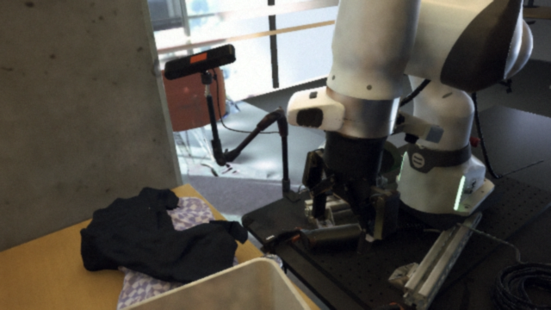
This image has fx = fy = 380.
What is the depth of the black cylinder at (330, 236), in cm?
79.5
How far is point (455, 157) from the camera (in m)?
0.738
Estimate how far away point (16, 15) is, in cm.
74.1
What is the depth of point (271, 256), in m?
0.700
